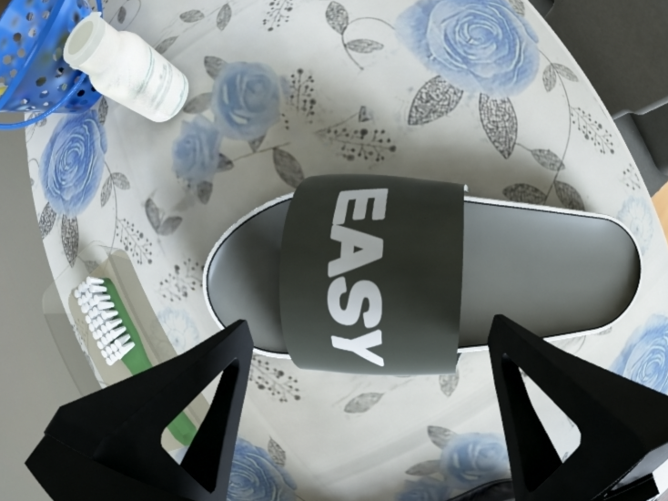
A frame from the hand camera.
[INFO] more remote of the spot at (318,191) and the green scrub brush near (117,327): The green scrub brush near (117,327)
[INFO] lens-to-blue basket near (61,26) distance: 13.6 cm
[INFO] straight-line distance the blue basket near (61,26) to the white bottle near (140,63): 8.8 cm
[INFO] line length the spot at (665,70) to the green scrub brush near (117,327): 54.7 cm
